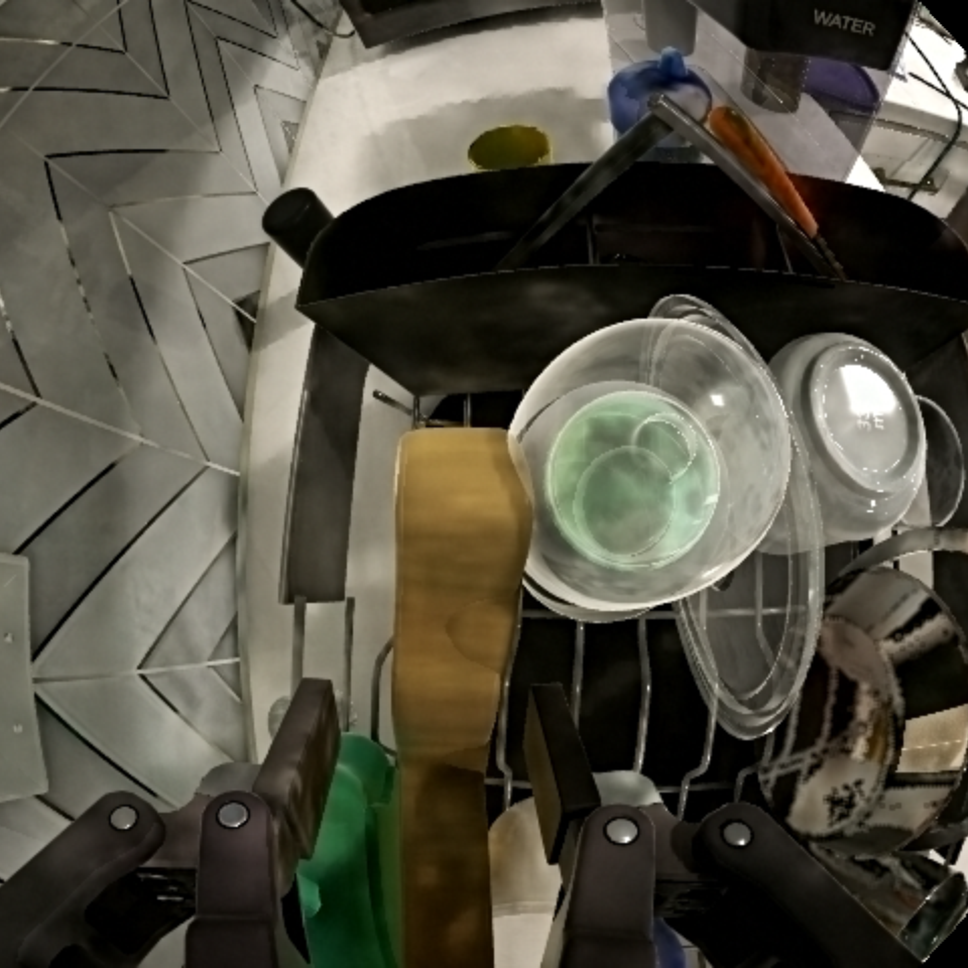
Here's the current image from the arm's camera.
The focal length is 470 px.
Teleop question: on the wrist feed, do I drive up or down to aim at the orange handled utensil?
up
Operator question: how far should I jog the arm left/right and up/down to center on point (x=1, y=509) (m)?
left by 0.222 m and up by 0.027 m
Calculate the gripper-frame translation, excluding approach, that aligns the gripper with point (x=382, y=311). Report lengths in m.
left by 0.022 m and up by 0.100 m
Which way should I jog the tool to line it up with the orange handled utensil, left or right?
right
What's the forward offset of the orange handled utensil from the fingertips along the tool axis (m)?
0.040 m
